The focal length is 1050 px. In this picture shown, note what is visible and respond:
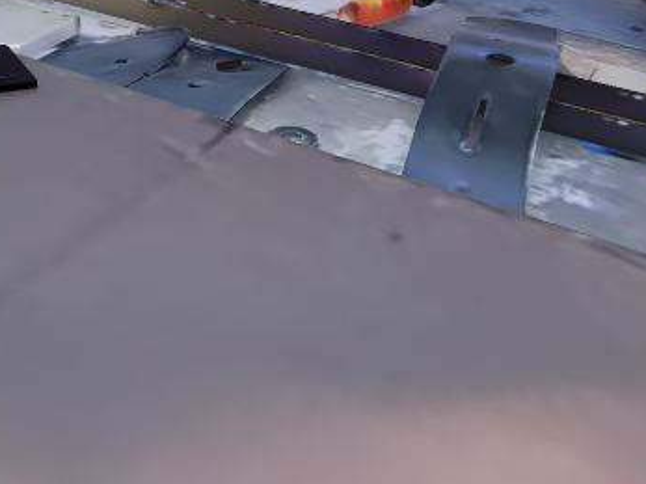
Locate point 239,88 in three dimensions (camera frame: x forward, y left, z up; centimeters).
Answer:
(73.5, 5.9, 10.8)

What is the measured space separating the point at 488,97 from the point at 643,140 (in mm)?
105

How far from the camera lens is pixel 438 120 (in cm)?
70.2

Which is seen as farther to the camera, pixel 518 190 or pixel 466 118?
pixel 466 118

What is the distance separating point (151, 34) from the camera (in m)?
0.82

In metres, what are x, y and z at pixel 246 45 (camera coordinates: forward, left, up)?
(0.818, 0.060, 0.153)

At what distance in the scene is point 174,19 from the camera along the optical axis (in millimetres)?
836

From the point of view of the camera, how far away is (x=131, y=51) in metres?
0.78

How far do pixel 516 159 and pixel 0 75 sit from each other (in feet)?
1.05

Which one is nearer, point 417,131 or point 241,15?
point 417,131

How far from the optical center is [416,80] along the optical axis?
771 millimetres

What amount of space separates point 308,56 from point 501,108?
0.540 feet

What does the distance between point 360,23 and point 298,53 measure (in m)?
0.09

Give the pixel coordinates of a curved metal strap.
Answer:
(511, 166)

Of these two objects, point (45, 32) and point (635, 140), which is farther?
point (45, 32)

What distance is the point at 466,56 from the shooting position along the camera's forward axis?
758 mm

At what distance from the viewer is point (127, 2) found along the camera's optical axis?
848 mm

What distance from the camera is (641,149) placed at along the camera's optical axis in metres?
0.72
